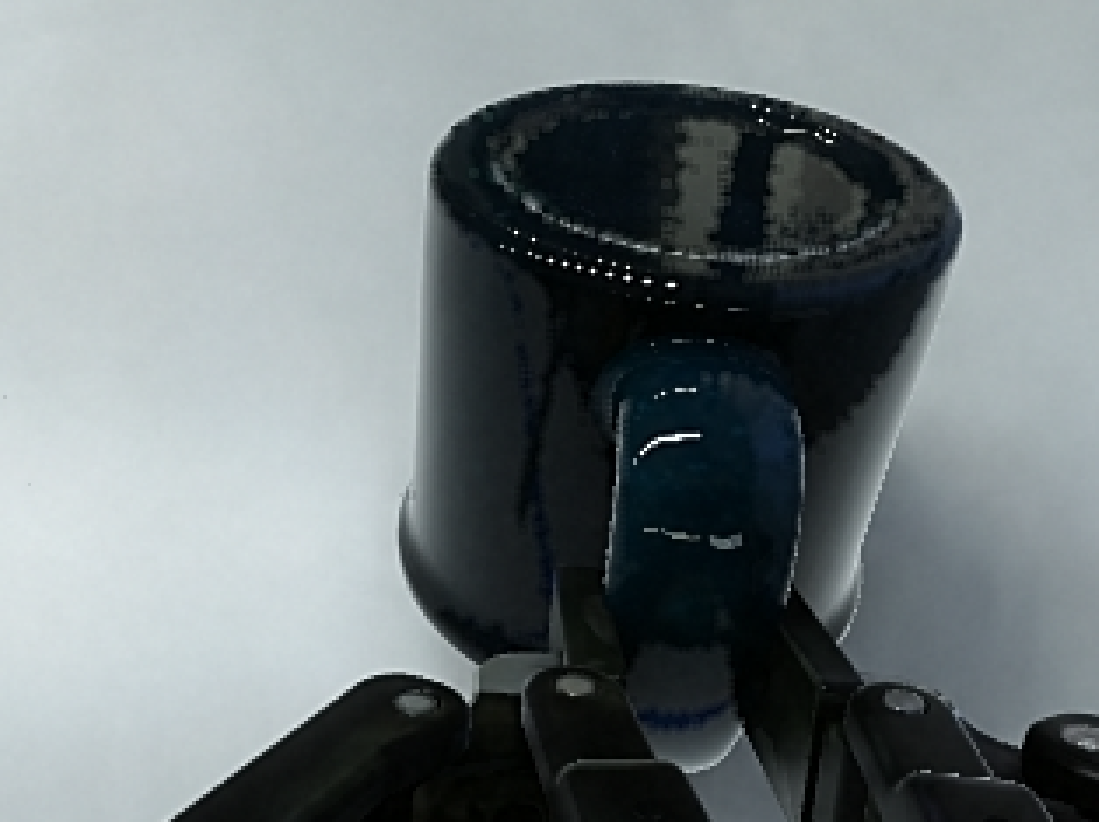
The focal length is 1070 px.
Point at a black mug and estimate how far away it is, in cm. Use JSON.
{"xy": [680, 239], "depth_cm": 17.4}
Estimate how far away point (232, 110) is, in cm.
33.6
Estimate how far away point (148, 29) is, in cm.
35.2
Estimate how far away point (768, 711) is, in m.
0.15
